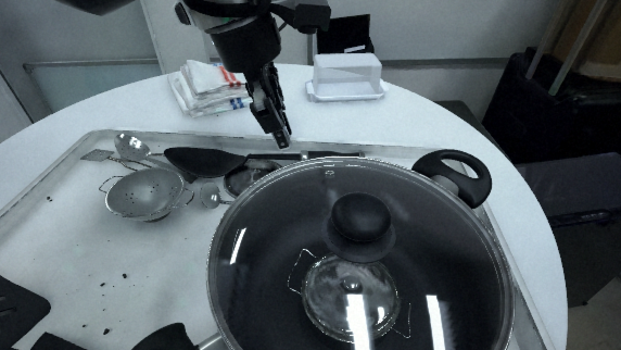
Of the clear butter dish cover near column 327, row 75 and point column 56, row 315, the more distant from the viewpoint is the clear butter dish cover near column 327, row 75.
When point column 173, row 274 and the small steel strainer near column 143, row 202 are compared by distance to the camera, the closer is point column 173, row 274.
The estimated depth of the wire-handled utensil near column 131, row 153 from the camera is 0.53 m.
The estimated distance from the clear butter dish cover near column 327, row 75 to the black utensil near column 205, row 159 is 0.31 m.
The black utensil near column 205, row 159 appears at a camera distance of 0.52 m.
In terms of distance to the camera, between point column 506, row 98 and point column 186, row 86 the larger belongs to point column 506, row 98.
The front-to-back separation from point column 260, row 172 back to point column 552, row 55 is 0.60 m.
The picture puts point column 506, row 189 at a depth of 0.49 m.
